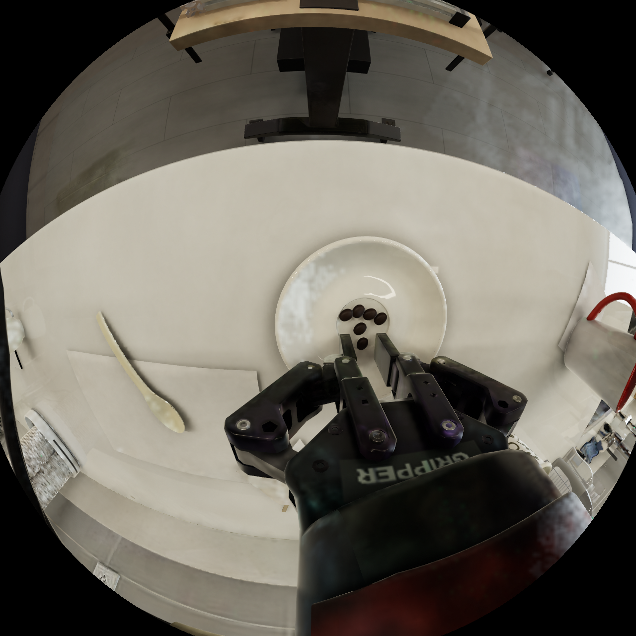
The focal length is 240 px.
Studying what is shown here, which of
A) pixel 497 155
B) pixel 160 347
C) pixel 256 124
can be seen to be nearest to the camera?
pixel 160 347

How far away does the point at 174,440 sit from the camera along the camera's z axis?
21.3 centimetres

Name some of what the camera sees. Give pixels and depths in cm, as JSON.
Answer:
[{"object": "cream spoon", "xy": [169, 416], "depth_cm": 19.6}]

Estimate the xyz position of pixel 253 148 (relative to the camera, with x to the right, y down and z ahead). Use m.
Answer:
(-0.044, -0.116, 0.128)

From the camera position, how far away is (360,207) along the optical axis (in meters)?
0.143

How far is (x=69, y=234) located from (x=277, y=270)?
24.3cm

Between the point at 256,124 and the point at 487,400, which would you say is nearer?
the point at 487,400

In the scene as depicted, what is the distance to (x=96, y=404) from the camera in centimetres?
20.4

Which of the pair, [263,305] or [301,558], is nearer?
[301,558]

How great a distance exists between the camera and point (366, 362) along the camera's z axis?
6.84 inches

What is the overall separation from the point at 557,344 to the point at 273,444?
328 millimetres

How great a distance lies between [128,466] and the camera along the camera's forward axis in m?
0.253

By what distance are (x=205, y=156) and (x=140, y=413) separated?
268 millimetres

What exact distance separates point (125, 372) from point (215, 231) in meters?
0.178

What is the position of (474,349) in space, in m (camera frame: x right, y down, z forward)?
(0.141, 0.028, 0.178)

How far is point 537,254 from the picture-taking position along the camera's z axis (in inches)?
5.81

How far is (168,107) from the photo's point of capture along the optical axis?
0.696m

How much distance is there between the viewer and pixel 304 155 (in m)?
0.131
